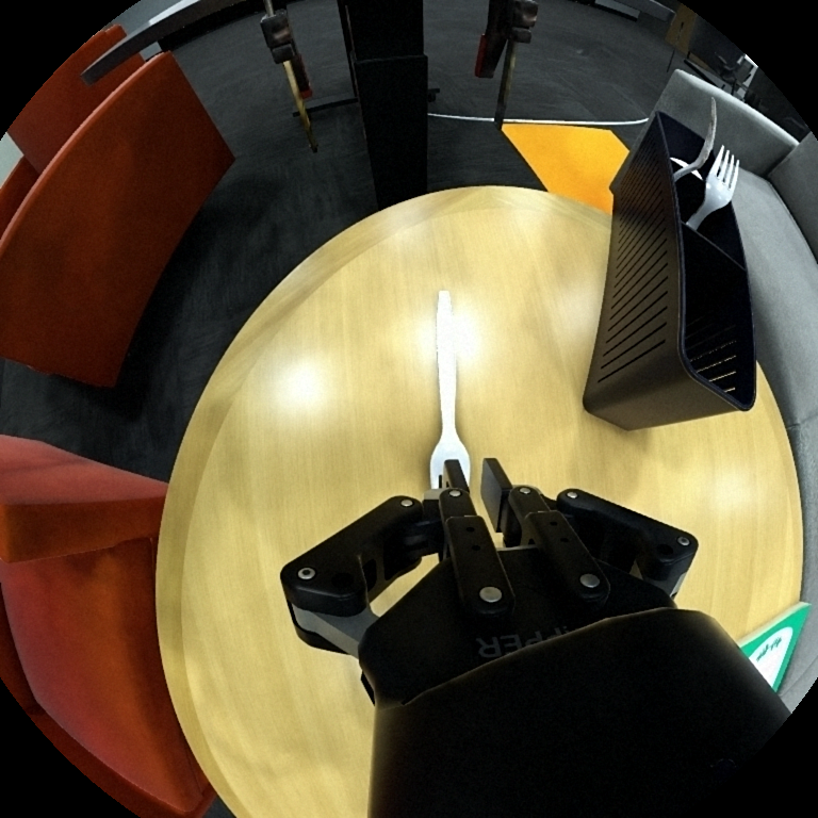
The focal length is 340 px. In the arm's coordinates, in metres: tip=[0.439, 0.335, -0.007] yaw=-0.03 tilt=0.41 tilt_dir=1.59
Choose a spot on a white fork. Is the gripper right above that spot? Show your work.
White fork: at (444, 352)
Spot straight below the gripper: (461, 474)
Offset right in the image ~ -0.008 m
Offset up in the image ~ 0.081 m
Image right, in the arm's axes = (cos(yaw), sin(yaw)) = (cos(-0.03), sin(-0.03)) = (1.000, -0.030)
Image up, in the arm's axes = (-sin(yaw), cos(yaw)) = (0.030, 1.000)
Move = offset right * image right + offset up * image up = -0.008 * (1.000, -0.030) + 0.081 * (0.030, 1.000) = (-0.006, 0.081) m
New position = tip + move = (0.439, 0.335) + (-0.006, 0.081) = (0.433, 0.416) m
Distance to move = sqrt((-0.006)**2 + 0.081**2) = 0.081 m
Lined up (within 0.02 m)? 0.081 >= 0.02, so no
